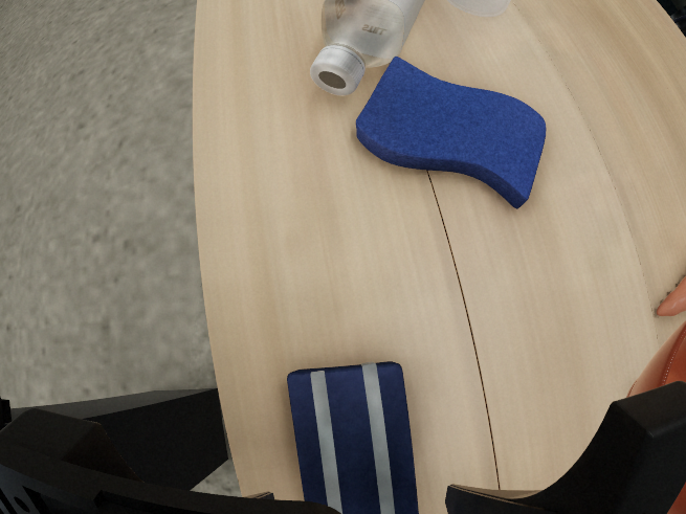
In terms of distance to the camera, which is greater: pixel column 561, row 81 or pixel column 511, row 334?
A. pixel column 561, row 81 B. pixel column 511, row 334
A
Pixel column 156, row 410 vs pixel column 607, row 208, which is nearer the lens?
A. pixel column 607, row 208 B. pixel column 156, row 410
A
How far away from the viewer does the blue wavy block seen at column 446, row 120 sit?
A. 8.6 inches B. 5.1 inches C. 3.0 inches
A
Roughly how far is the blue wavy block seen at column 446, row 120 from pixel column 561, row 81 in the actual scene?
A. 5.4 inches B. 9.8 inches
A
